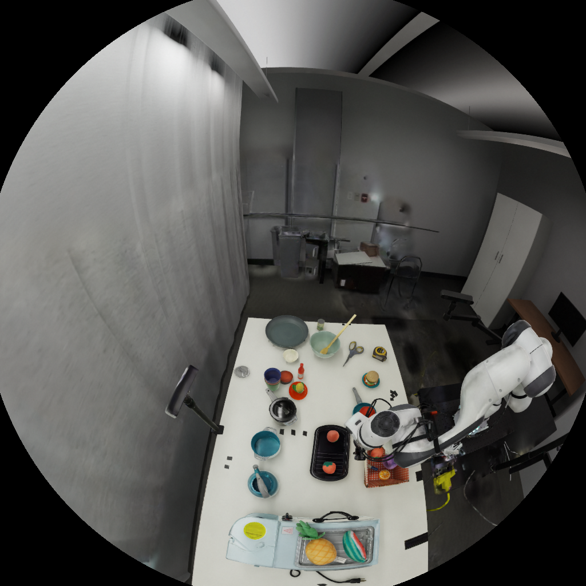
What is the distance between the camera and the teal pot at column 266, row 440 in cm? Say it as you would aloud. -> seventy-five centimetres
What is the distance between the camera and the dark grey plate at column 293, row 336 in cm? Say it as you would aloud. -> one hundred twenty-five centimetres
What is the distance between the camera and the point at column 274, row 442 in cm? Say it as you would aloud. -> seventy-five centimetres
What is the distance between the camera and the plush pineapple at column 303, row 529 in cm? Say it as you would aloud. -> thirty-three centimetres
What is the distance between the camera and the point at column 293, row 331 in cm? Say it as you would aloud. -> one hundred twenty-eight centimetres
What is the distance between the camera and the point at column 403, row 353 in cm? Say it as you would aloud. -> two hundred five centimetres
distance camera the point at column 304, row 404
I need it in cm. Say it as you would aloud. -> ninety-one centimetres
